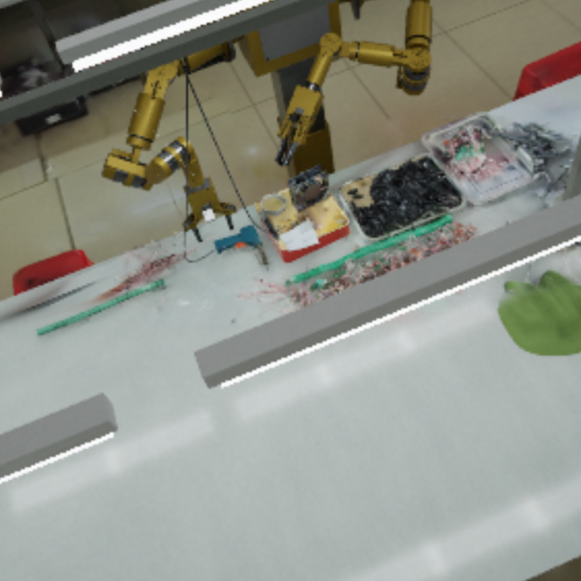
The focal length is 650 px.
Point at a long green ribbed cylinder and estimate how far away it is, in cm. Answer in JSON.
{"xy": [391, 242], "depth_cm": 198.6}
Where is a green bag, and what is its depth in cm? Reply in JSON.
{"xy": [557, 307], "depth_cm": 173.4}
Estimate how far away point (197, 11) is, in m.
1.310
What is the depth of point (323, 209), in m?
2.060
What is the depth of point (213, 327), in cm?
194.0
